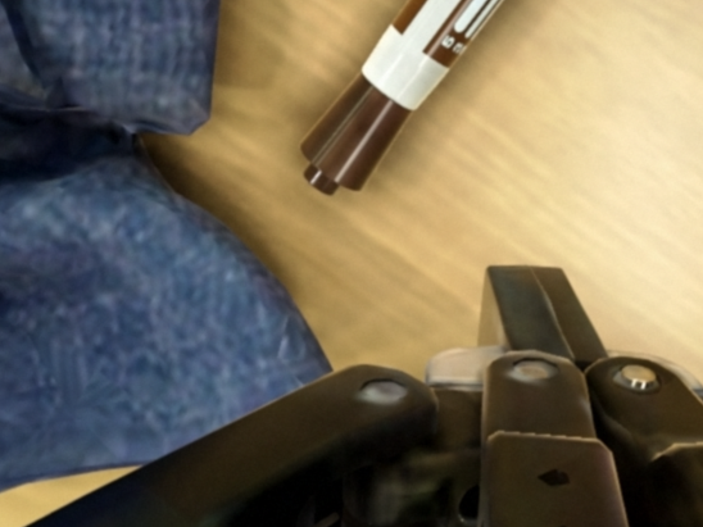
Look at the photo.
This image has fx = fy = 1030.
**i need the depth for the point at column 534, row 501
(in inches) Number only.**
3.6

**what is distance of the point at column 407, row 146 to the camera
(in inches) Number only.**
10.1

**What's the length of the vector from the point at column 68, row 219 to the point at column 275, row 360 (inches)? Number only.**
2.2

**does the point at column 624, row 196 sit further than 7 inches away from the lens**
Yes.

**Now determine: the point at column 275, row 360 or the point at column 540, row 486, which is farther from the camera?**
point at column 275, row 360

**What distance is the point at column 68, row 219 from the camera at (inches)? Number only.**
9.1

